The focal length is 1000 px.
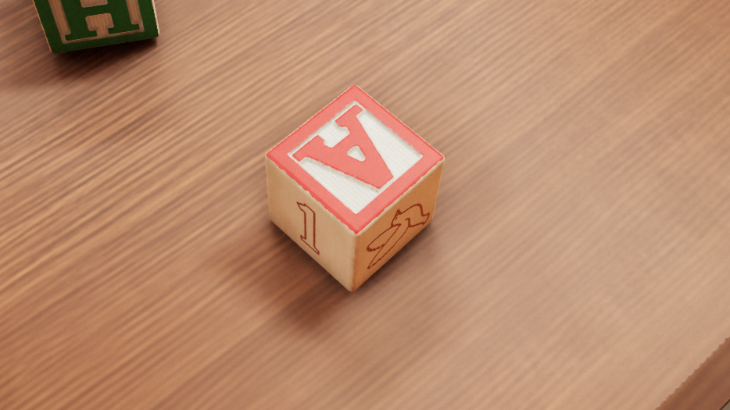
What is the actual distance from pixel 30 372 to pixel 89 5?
0.319 feet

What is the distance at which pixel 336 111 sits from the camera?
0.771 feet

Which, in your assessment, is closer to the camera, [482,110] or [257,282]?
[257,282]

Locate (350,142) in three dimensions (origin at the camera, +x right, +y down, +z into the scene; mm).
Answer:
(-3, -14, 231)

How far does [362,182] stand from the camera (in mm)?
226

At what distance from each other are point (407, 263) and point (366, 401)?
3.8 cm

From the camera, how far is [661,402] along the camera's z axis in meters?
0.234

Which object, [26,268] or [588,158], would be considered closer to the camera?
[26,268]

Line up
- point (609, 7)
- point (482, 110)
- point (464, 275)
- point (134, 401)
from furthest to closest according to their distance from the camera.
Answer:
1. point (609, 7)
2. point (482, 110)
3. point (464, 275)
4. point (134, 401)

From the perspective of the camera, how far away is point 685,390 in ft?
0.774

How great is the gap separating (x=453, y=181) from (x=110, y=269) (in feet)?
0.297

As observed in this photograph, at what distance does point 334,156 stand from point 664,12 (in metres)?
0.126

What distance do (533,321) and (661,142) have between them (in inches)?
2.64

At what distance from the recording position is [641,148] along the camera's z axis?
0.271 metres

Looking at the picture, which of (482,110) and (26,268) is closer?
(26,268)

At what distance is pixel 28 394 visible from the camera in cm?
22.8

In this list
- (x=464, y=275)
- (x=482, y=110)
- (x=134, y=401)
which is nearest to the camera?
(x=134, y=401)

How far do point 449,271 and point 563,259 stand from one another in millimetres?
29

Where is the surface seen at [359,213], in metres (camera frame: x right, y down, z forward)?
(-0.001, 0.002, 0.221)

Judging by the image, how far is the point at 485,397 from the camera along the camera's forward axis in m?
0.233

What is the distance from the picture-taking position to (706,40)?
29.2 centimetres

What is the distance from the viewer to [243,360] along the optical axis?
0.235 meters

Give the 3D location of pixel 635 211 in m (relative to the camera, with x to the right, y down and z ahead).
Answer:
(0.071, 0.002, 0.261)
